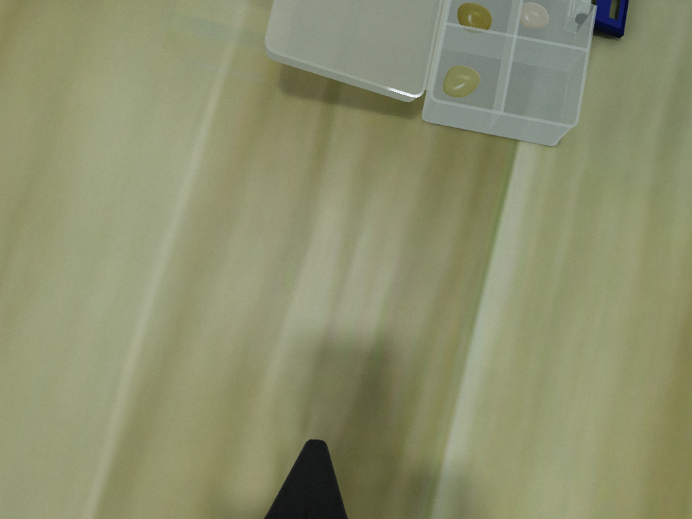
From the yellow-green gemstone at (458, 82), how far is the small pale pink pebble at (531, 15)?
~4.6 cm

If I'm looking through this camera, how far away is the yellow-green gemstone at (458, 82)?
~22.1 cm

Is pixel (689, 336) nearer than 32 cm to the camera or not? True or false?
True

